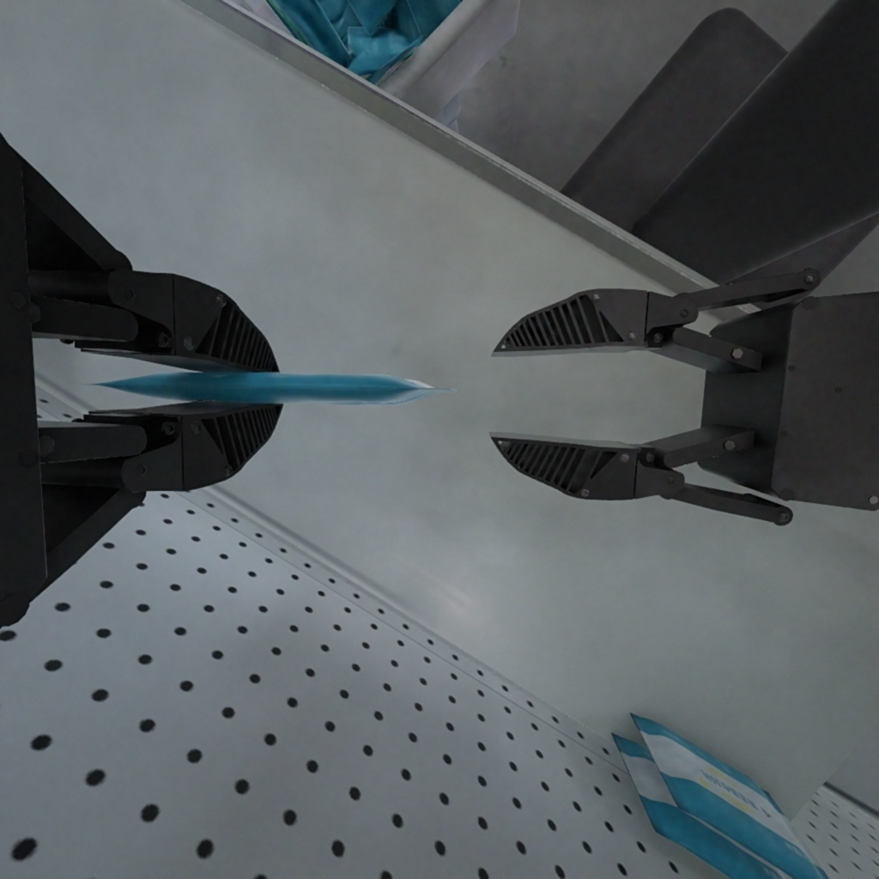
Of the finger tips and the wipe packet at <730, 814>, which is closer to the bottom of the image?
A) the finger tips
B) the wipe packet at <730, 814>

B

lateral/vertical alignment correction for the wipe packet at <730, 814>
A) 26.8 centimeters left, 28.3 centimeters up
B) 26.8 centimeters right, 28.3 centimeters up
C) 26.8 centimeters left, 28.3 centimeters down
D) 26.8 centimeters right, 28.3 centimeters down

D

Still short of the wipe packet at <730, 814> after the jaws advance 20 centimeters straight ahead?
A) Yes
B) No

B

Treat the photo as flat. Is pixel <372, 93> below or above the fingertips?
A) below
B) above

B

